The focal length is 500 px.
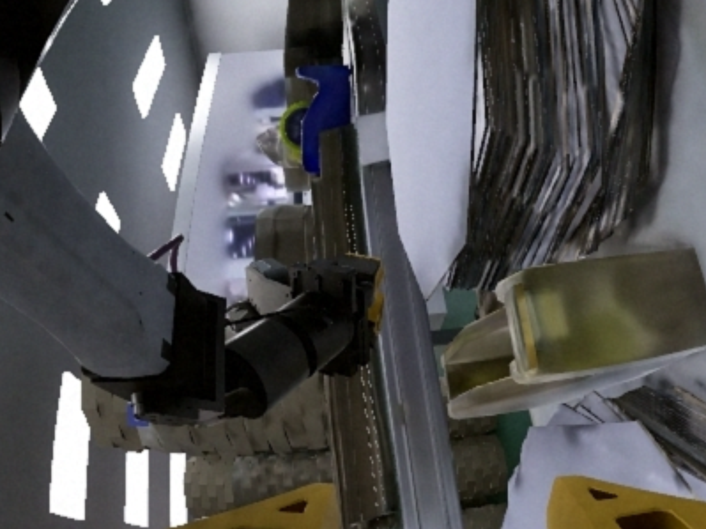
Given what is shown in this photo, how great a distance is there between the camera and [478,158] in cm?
26.3

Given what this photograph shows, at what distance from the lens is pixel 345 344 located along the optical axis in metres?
0.399

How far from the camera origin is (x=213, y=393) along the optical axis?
29.8 cm

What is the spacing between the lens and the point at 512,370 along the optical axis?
0.774 feet

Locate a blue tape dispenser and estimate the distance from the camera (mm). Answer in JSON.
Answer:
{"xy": [328, 110], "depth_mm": 881}

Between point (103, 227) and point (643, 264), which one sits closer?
point (103, 227)

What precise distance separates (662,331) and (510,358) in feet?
0.677

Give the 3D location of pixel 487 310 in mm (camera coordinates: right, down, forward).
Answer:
(140, 49, 504)

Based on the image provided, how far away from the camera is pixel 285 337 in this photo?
1.129ft

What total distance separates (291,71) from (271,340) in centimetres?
99.5

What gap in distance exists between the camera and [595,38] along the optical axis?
0.236 meters

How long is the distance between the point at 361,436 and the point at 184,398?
1.019 feet

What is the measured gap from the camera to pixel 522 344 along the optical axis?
22.1 centimetres

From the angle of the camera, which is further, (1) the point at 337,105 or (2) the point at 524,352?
(1) the point at 337,105

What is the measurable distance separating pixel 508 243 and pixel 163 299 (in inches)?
8.76

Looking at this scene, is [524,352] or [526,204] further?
[526,204]

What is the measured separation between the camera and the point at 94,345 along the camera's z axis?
0.745 ft

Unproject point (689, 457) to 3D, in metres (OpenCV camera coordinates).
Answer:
(0.164, 0.101, 0.196)
